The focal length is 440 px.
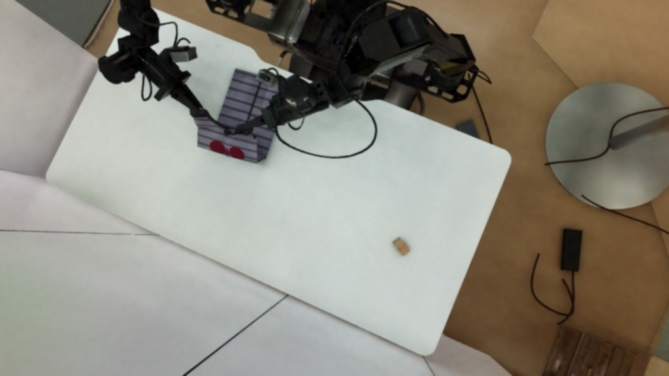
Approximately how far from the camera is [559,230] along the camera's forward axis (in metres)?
1.898

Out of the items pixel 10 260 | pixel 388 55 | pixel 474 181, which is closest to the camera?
pixel 10 260

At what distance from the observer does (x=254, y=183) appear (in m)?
1.224

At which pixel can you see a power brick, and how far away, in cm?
[574,237], 185.7 cm

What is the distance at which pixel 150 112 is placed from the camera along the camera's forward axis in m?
1.265

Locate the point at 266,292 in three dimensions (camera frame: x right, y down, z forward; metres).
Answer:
(-0.173, 0.264, 1.115)

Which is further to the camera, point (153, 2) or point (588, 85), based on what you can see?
point (153, 2)

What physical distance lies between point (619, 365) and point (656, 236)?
74.1 cm

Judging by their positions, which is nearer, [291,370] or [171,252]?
[291,370]

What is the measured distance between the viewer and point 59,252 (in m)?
0.708

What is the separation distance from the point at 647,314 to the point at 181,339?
6.550ft

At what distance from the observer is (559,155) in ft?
6.307

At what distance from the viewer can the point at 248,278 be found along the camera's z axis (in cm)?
118.7

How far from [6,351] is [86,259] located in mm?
375

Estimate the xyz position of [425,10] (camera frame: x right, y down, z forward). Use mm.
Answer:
(424, -829, 2048)

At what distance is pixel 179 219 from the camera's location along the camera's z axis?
1.223 metres

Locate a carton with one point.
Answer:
(556, 363)

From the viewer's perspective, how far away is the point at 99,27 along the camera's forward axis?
6.930 feet

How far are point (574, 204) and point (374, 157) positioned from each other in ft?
3.841
